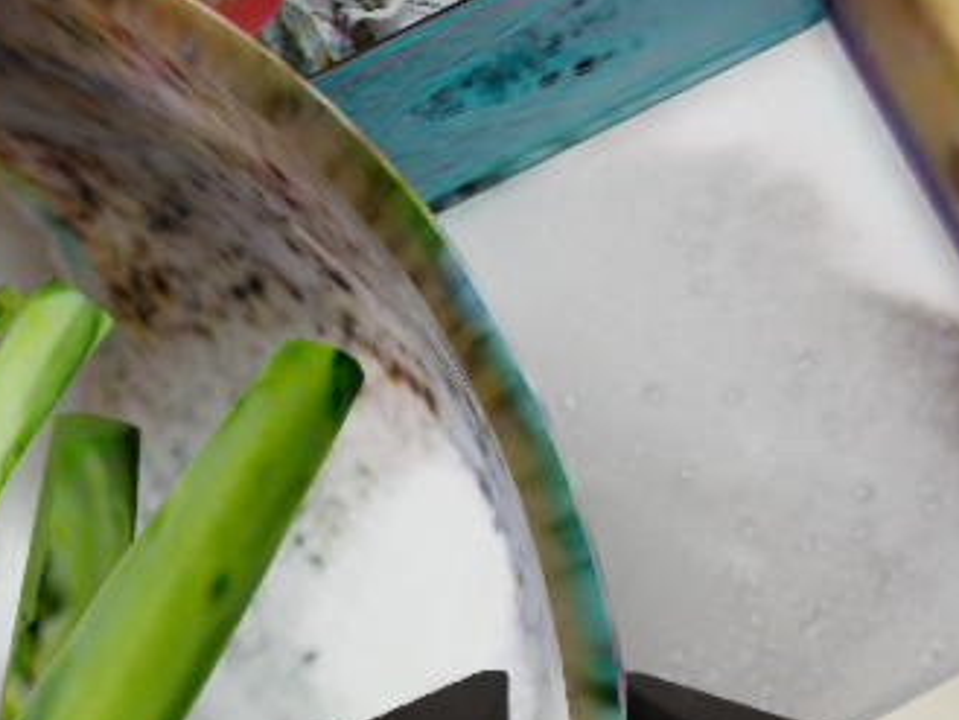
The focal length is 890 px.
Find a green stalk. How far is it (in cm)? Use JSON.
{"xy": [214, 561], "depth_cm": 9.9}
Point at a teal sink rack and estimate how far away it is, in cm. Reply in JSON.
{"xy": [459, 80], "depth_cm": 15.5}
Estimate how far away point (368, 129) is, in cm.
15.5
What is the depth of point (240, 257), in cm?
12.4
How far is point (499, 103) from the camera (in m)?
0.154
